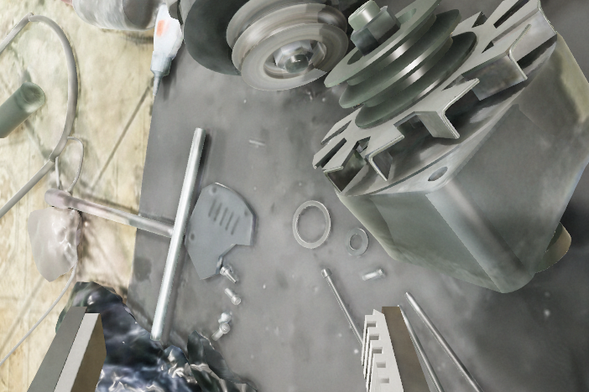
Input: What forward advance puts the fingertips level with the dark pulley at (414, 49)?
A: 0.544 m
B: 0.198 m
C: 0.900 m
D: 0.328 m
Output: B
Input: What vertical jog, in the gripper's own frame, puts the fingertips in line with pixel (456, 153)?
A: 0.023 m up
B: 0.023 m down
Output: B
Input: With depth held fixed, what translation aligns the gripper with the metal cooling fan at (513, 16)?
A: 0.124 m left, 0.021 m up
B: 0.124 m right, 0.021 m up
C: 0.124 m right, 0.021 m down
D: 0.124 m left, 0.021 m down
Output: B
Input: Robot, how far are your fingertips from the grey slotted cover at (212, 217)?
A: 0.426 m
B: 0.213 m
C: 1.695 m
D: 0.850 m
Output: A
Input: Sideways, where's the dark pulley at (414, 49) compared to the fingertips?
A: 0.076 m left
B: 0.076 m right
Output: B
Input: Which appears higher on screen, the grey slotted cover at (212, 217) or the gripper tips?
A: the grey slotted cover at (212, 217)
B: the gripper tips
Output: A
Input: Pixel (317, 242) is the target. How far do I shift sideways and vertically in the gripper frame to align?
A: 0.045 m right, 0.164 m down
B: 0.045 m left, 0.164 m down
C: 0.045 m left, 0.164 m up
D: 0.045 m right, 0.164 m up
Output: A
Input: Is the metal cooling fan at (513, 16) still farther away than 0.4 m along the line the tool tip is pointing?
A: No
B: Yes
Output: A
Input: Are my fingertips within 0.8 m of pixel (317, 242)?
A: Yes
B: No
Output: A
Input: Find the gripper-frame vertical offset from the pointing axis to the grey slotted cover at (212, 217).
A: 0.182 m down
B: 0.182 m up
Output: A
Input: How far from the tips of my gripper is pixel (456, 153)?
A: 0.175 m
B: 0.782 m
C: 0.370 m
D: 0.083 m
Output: A
